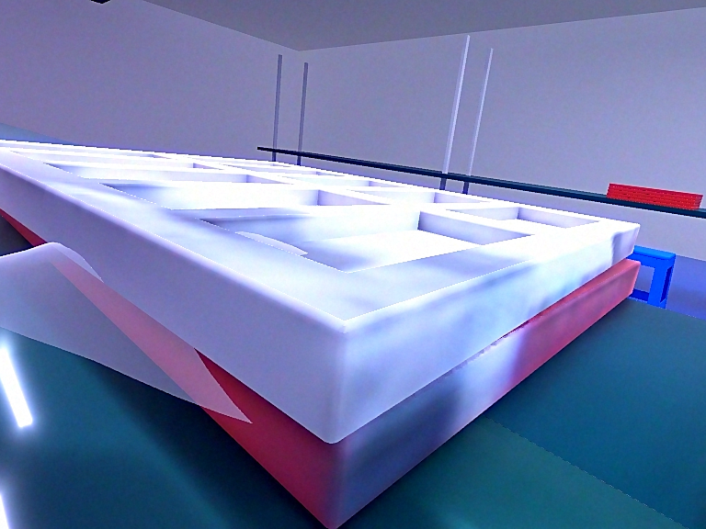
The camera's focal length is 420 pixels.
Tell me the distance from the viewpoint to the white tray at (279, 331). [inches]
4.0 inches
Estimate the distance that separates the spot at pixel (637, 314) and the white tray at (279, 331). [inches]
13.2 inches
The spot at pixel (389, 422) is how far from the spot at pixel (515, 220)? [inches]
14.7 inches
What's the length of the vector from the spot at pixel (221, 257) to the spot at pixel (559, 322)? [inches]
7.2 inches
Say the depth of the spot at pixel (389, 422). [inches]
4.6 inches
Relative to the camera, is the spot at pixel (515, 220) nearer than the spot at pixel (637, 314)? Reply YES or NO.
NO
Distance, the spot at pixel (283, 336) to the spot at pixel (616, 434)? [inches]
5.9 inches
